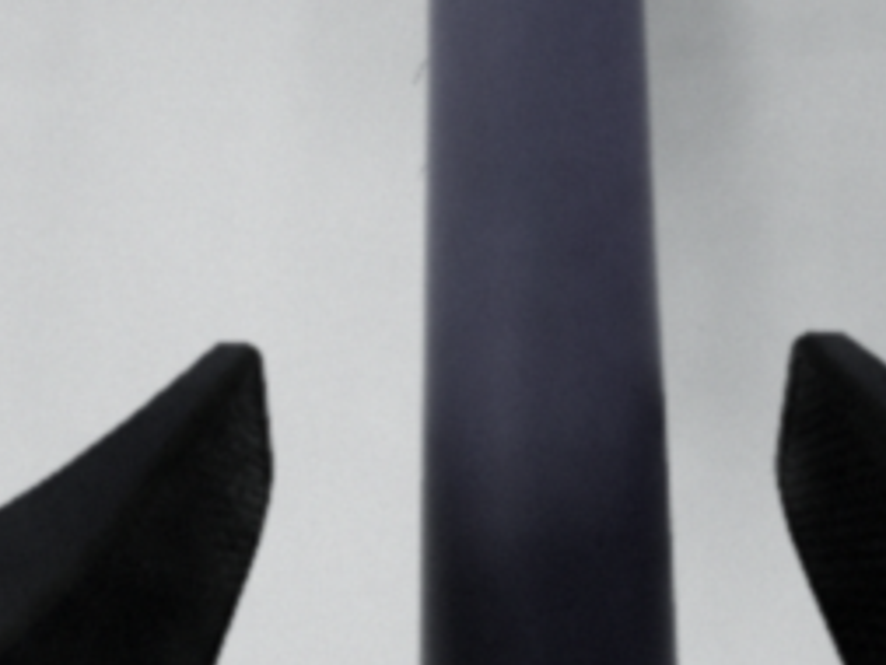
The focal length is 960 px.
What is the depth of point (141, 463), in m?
0.09
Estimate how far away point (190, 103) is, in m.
0.26
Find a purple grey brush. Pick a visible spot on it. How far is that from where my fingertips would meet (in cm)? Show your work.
Where the fingertips would meet: pixel (518, 403), depth ~ 12.3 cm
Purple grey brush: pixel (509, 5), depth ~ 11.6 cm
Ahead = object depth - fingertip depth = 11.6 - 12.3 = -0.7 cm
Right of the fingertips ~ -0.2 cm
Down from the fingertips ~ -4.9 cm
Straight-line distance = sqrt(ahead**2 + right**2 + down**2) = sqrt((-0.7)**2 + (-0.2)**2 + (-4.9)**2) = 5.0 cm
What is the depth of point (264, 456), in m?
0.12
